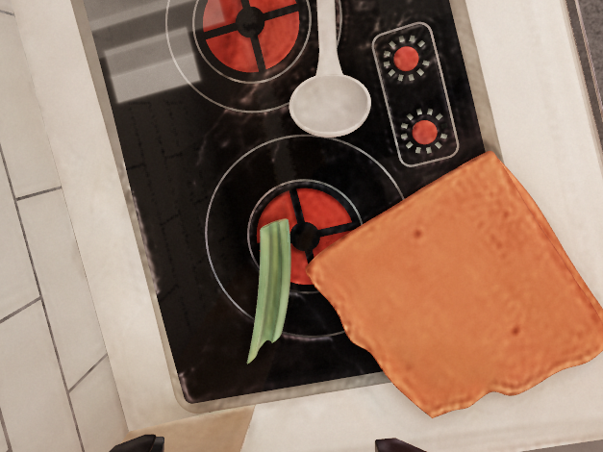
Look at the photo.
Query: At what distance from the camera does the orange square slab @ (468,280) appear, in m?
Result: 0.230
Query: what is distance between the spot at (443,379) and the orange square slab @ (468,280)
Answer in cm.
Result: 5.2
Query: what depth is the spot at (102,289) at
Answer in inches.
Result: 10.6
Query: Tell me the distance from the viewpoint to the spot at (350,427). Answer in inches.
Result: 10.6
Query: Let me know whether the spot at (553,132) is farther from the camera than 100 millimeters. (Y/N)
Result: Y
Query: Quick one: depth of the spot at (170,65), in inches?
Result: 8.9
